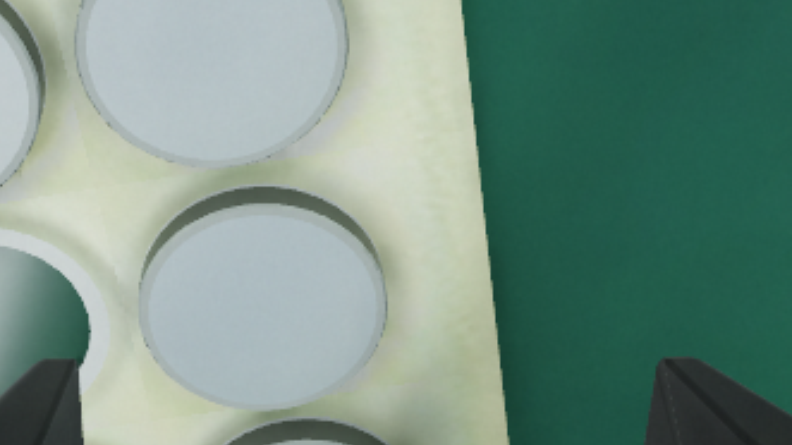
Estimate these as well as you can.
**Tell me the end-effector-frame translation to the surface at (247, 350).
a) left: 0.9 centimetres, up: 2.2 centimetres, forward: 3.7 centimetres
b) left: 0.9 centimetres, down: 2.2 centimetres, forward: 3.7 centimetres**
b

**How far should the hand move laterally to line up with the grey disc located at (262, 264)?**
Left: 0.8 centimetres.

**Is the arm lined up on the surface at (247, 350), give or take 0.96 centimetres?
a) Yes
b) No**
b

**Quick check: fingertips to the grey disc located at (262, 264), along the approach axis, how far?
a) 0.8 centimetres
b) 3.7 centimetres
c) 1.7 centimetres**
b

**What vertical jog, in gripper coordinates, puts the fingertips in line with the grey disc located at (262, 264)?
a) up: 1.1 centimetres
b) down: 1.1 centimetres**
b

